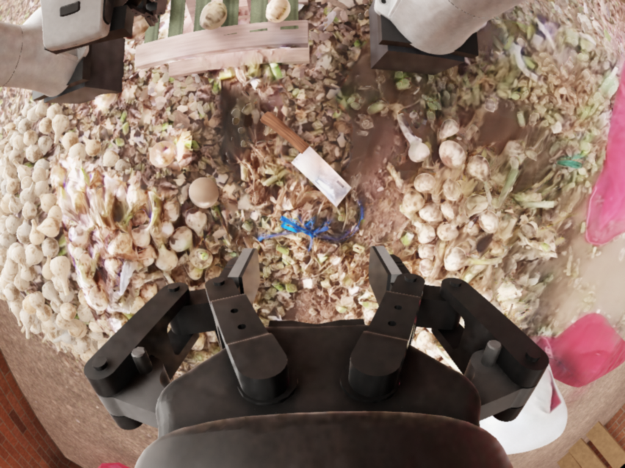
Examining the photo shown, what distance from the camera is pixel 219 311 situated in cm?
8.5

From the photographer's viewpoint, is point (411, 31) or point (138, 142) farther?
point (138, 142)

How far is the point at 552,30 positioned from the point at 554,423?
1.110 m

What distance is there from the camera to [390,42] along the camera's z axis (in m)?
0.369

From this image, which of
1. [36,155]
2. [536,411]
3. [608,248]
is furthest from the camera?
[608,248]

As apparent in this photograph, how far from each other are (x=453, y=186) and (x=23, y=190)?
962mm

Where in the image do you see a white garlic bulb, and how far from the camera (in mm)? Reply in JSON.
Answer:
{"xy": [415, 144], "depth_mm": 535}

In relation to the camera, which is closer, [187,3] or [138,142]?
[187,3]

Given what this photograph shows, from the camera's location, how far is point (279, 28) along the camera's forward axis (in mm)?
367

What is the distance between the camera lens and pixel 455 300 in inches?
3.84

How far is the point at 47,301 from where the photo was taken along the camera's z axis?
0.493 meters

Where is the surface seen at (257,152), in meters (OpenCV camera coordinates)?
(-0.106, -0.158, 0.542)

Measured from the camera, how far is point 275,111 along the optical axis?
0.550 metres

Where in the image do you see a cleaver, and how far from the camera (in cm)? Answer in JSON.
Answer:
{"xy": [307, 157], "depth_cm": 54.9}

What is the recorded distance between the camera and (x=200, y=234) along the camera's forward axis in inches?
24.09

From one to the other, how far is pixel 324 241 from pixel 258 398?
21.71 inches

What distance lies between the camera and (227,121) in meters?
0.551

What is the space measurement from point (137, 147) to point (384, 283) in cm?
65.4

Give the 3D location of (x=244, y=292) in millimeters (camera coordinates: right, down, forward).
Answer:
(-30, 26, 123)
